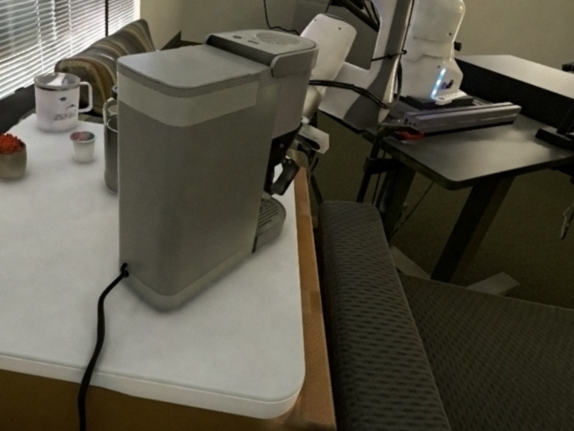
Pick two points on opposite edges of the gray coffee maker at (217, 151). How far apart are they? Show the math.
Actual size: about 32.1 cm
Edge pixels: (217, 32), (219, 276)
Size in the image = sqrt((219 - 217)^2 + (276 - 32)^2) = 244 px
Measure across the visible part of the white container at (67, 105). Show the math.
Actual size: about 12.2 cm
Edge pixels: (35, 107), (92, 105)
Size in the image = sqrt((92 - 35)^2 + (107 - 105)^2) = 57 px
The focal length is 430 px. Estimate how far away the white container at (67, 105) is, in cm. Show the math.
Depth = focal length * actual size / size in the image = 430 * 12.2 / 57 = 92.0 cm
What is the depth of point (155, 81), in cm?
40.7
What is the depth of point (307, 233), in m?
0.794
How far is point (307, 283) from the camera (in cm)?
67.6
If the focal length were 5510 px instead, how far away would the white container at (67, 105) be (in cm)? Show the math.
Depth = focal length * actual size / size in the image = 5510 * 12.2 / 57 = 1179.3 cm
